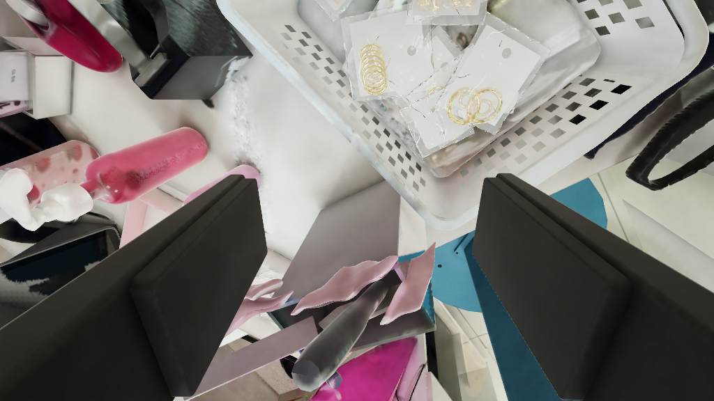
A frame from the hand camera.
For this image, is the camera closer to the red pump bottle seen at (128, 173) or not, when compared with the white basket seen at (638, 53)?
a. Yes b. No
b
Do you think the surface at (542, 106) or the mirrored organiser box seen at (353, 292) is closer to the camera?
a. the mirrored organiser box seen at (353, 292) b. the surface at (542, 106)
a
How far away does the surface at (55, 262) sit from the point where this was shot?
a. 0.351 m b. 0.248 m c. 0.495 m
a
Which is nearer to us in this shot, the surface at (236, 223) or the surface at (142, 346)?
a. the surface at (236, 223) b. the surface at (142, 346)
b
Tell me if the surface at (70, 222) is farther away than the surface at (28, 131).
a. Yes b. No
a
I need to know if the surface at (176, 202) is closer than 0.15 m to the camera.
a. No b. Yes
a
What's the straight distance from the mirrored organiser box seen at (353, 292) over to the white basket seen at (638, 53)?
a. 0.237 m b. 0.371 m c. 0.906 m d. 0.580 m
a
